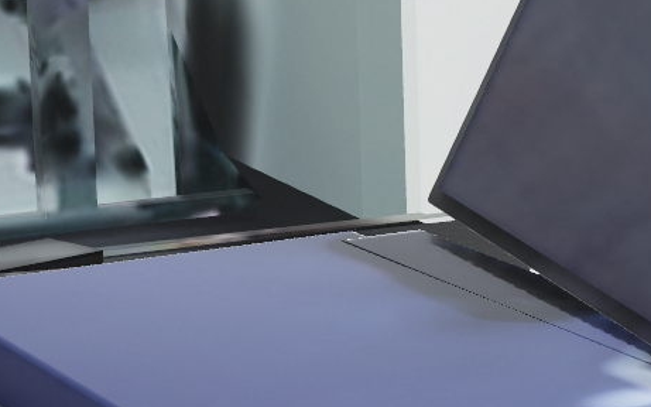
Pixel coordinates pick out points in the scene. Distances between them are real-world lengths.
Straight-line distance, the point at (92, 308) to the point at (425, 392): 1 foot.
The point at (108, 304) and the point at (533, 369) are 1 foot apart.
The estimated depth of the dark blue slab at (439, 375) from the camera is 5 feet.
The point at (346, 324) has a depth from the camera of 6 feet.
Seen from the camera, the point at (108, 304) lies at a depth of 6 feet.
